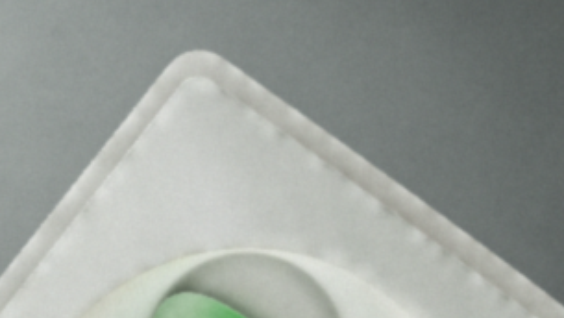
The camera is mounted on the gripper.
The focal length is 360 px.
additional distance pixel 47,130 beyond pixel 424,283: 0.13 metres
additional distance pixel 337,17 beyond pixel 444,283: 0.16 metres
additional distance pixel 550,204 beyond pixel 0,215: 0.03 metres
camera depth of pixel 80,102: 0.21 metres
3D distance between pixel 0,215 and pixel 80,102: 0.08 metres
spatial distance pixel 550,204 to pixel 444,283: 0.19 metres
